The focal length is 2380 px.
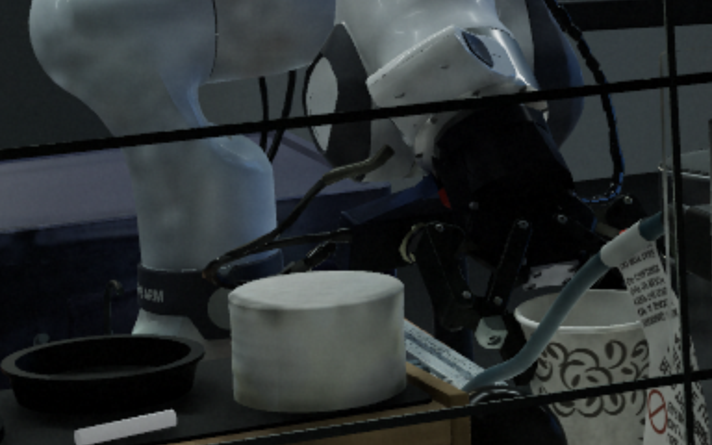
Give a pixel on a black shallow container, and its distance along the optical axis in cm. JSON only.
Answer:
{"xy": [101, 382], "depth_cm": 84.1}

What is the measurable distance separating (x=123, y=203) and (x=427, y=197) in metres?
0.77

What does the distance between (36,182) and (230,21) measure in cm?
53.0

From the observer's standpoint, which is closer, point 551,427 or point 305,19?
point 551,427

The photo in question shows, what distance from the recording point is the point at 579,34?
1665 millimetres

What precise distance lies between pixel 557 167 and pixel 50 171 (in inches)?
41.62

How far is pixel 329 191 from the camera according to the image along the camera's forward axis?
2117 millimetres

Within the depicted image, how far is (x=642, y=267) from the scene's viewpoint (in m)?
0.94

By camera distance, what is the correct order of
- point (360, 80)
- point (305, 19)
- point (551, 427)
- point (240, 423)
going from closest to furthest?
point (240, 423) → point (551, 427) → point (360, 80) → point (305, 19)

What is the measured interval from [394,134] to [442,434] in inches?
26.96

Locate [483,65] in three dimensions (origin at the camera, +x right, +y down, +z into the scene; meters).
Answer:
(0.074, -0.091, 1.381)

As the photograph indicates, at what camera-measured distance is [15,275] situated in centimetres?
205.8

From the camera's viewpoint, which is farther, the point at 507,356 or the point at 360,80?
the point at 360,80

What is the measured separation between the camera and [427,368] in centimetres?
211.2

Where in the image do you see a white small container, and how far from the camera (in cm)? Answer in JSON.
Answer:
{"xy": [334, 319], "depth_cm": 82.6}

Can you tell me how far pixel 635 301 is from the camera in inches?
37.29

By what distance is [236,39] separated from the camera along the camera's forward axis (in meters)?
1.84

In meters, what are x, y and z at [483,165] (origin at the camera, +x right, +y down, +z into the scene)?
(0.074, -0.033, 1.382)

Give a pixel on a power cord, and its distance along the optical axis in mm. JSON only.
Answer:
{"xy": [610, 253], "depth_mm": 945}

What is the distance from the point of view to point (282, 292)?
2.789 ft
